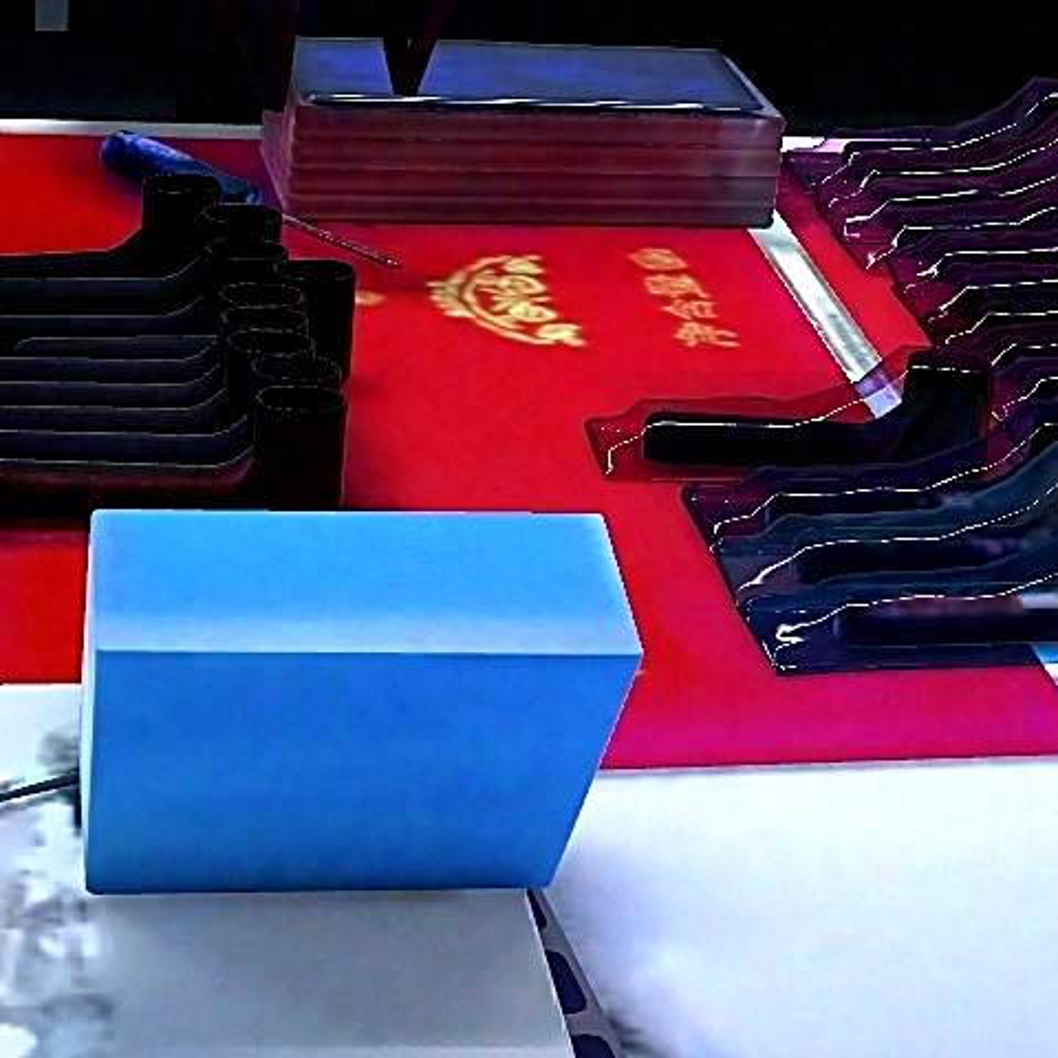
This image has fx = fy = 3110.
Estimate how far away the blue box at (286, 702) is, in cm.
83.4
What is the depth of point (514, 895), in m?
0.885
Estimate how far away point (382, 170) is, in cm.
142.4
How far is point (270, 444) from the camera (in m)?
1.123
